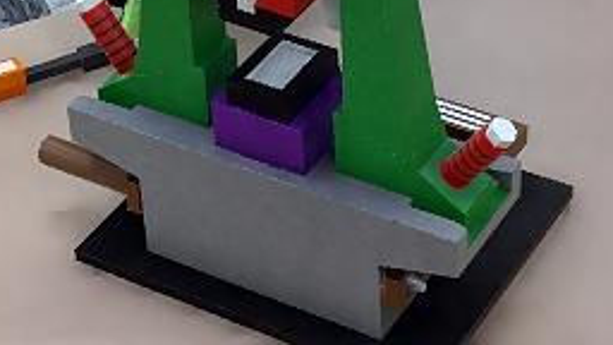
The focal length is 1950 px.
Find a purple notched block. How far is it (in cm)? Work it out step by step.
Location: (293, 109)
Edges: (259, 162), (300, 38)
Size in the image = sqrt((300 - 259)^2 + (162 - 38)^2) = 131 px
Actual size: about 6.5 cm
Depth = focal length * actual size / size in the image = 1950 * 6.5 / 131 = 96.8 cm
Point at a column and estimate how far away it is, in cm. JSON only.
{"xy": [413, 142], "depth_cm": 91.1}
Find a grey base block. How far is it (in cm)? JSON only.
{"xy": [274, 274], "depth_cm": 98.1}
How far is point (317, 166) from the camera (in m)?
0.949
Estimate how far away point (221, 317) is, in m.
0.993
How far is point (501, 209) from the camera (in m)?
0.938
